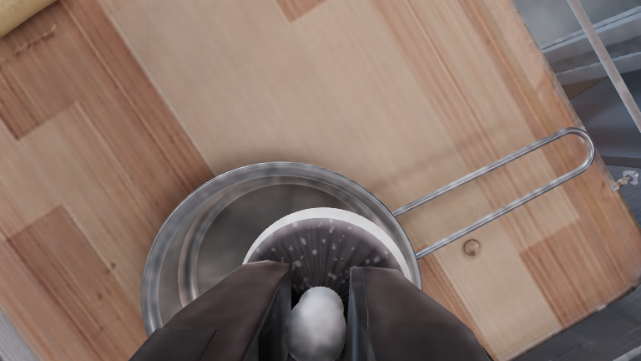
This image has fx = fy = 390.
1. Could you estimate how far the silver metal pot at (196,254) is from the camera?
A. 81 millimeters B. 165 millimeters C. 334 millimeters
B. 165 millimeters
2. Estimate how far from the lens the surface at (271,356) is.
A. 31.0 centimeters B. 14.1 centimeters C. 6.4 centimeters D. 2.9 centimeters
C. 6.4 centimeters
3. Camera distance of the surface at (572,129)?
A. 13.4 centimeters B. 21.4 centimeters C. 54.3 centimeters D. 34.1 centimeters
A. 13.4 centimeters
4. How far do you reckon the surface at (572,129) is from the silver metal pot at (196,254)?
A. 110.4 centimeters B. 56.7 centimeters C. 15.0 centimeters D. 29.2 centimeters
C. 15.0 centimeters
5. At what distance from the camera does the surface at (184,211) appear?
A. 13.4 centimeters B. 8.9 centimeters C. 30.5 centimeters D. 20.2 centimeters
A. 13.4 centimeters
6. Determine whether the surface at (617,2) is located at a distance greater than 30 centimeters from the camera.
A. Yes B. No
A. Yes
